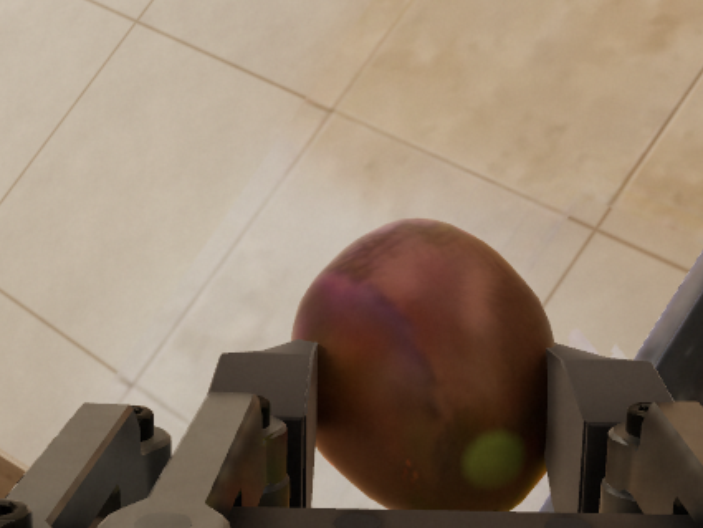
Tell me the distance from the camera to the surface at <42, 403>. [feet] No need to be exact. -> approximately 6 ft
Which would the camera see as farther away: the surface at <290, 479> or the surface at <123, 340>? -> the surface at <123, 340>
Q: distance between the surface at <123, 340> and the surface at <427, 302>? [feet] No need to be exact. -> approximately 6 ft
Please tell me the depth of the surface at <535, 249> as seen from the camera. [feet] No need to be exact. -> approximately 6 ft
